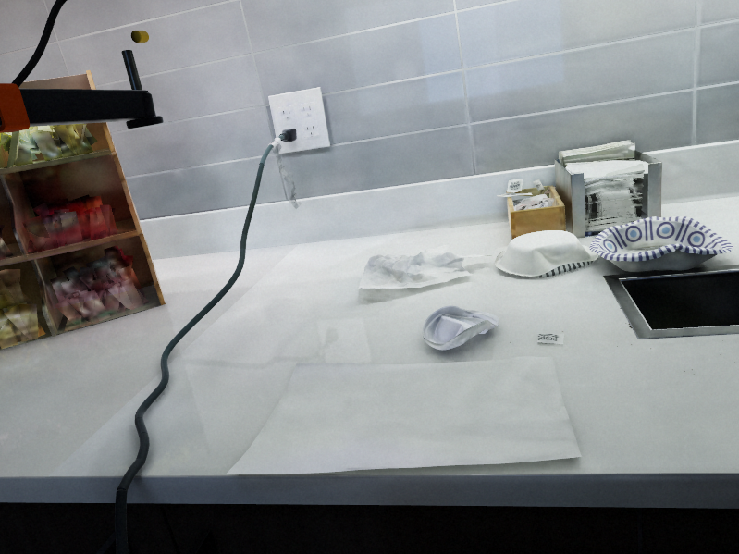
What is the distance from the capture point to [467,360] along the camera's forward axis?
0.579 m

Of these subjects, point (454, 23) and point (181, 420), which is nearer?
point (181, 420)

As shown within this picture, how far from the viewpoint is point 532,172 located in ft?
3.396

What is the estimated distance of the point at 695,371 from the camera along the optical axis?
48.9 cm

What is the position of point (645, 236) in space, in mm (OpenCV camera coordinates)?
(401, -59, 770)

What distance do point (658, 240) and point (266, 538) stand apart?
0.651 meters

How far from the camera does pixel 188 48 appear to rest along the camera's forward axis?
110.0 cm

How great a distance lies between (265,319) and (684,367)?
53.7 cm

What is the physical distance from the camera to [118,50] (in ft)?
3.711

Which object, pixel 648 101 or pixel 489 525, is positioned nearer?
pixel 489 525

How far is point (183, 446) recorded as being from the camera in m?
0.517

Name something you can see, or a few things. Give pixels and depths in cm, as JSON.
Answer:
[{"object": "power cord", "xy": [153, 396], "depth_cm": 60.8}, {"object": "crumpled white paper", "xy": [388, 269], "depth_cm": 85.9}, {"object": "white paper sheet", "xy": [311, 431], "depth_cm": 49.9}, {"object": "purple patterned paper bowl", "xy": [702, 245], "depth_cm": 72.8}]

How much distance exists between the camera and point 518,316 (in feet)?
2.155

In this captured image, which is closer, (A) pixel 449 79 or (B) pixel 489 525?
(B) pixel 489 525

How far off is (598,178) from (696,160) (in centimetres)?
25.2

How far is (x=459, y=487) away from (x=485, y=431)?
0.182ft

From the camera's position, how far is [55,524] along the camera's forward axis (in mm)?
554

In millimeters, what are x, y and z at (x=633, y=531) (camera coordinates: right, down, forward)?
(206, 199, 416)
